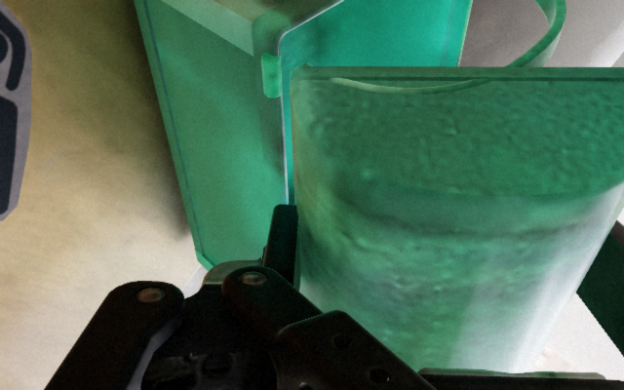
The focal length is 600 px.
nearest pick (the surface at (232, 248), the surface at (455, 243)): The surface at (455, 243).
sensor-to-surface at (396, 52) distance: 21.2 centimeters.
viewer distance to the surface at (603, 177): 10.6 centimeters.
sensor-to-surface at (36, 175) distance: 18.0 centimeters.
